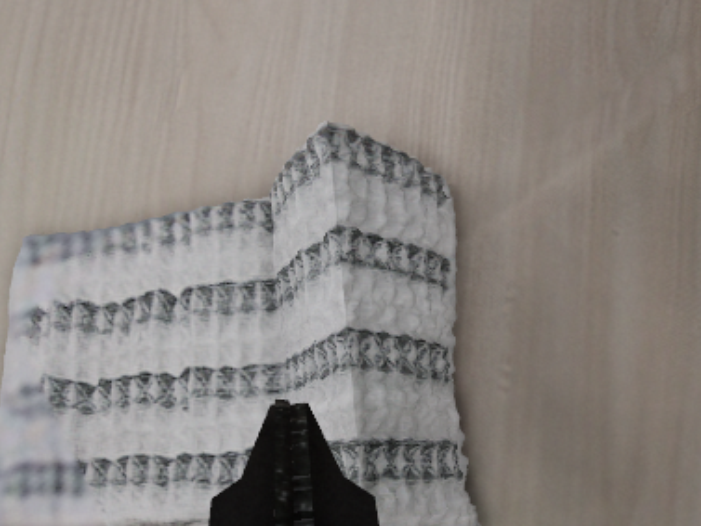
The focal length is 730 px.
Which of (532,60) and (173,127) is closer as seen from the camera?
(532,60)

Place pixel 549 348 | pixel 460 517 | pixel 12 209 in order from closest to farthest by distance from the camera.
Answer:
pixel 460 517 → pixel 549 348 → pixel 12 209

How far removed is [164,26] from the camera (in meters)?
0.363

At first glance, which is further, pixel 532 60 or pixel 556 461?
pixel 532 60

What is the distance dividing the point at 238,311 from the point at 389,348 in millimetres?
80

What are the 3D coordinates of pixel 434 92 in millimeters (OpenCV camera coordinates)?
(35, -72, 320)

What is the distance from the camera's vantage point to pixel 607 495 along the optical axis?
0.264 metres

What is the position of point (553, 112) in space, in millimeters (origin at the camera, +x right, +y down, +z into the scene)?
(80, -60, 306)

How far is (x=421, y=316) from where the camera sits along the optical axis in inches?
10.66

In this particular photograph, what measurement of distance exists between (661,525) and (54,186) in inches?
11.71

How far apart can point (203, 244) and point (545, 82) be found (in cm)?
15.6

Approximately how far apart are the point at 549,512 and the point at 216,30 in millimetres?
258

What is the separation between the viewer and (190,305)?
308 millimetres

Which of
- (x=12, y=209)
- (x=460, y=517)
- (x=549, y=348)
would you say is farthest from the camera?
(x=12, y=209)

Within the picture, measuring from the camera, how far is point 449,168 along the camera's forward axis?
1.015 feet

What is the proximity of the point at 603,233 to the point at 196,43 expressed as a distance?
0.676 ft

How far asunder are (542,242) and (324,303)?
9.4 centimetres

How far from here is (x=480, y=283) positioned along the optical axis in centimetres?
29.4

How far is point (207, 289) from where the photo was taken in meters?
0.308

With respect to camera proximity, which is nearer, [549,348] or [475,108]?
[549,348]

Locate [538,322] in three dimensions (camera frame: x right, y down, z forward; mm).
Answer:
(70, 23, 285)

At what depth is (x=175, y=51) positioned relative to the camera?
1.172 feet

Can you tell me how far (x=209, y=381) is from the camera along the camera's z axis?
0.988 ft
